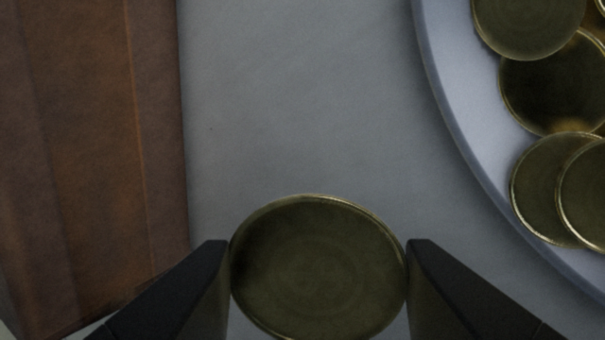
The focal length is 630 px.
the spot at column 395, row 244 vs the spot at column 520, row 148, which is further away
The spot at column 520, row 148.

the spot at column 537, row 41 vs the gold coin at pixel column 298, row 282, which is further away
The spot at column 537, row 41.

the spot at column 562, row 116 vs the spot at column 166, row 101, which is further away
The spot at column 166, row 101.

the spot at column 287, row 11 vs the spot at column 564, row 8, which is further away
The spot at column 287, row 11.

